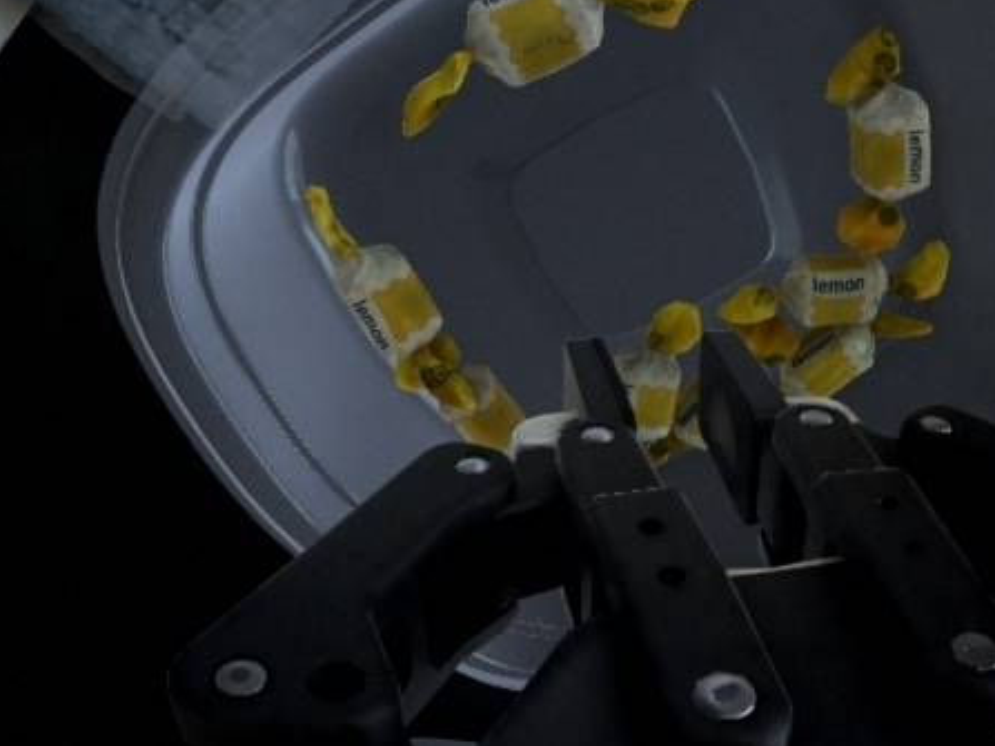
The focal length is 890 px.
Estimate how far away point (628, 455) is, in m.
0.119
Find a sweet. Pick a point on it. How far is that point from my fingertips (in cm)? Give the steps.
Where the fingertips would meet: pixel (649, 379), depth ≈ 17.2 cm
Sweet: pixel (826, 281), depth ≈ 18.4 cm
Ahead = object depth - fingertip depth = 18.4 - 17.2 = 1.2 cm
Right of the fingertips ≈ 4.2 cm
Down from the fingertips ≈ -1.9 cm
Straight-line distance = √(ahead² + right² + down²) = √(1.2² + 4.2² + (-1.9)²) = 4.8 cm
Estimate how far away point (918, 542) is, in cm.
8.9
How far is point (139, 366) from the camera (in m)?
0.208
